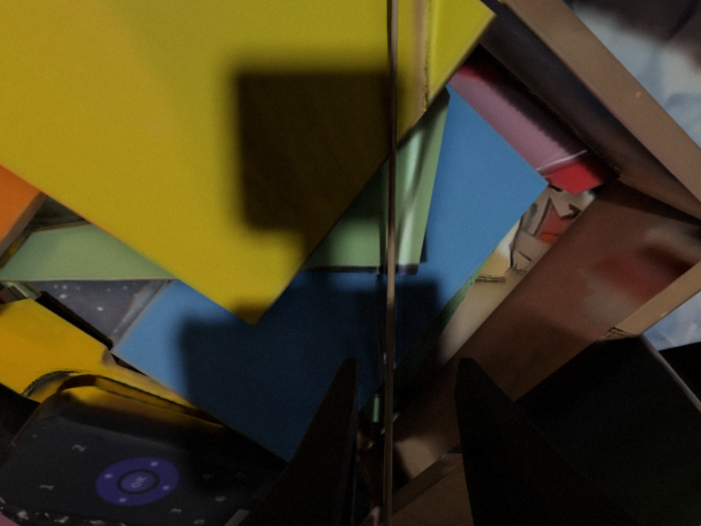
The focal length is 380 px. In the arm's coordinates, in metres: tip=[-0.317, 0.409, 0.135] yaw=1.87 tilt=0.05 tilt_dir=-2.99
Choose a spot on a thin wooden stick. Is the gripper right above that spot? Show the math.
Thin wooden stick: at (389, 310)
Going straight down, the gripper lands at: (395, 270)
Offset right in the picture ~ -0.002 m
Offset up in the picture ~ -0.006 m
Picture right, in the arm's axes = (cos(yaw), sin(yaw)) = (cos(1.87), sin(1.87)) = (-0.295, 0.956)
Picture up, in the arm's axes = (-sin(yaw), cos(yaw)) = (-0.956, -0.295)
Move = offset right * picture right + offset up * picture up = -0.002 * (-0.295, 0.956) + (-0.006) * (-0.956, -0.295) = (0.006, 0.000) m
Goal = tip + move = (-0.317, 0.409) + (0.006, 0.000) = (-0.311, 0.409) m
Distance to move = sqrt(0.006**2 + 0.000**2) = 0.006 m
Lined up (within 0.02 m)? 0.006 < 0.02, so yes
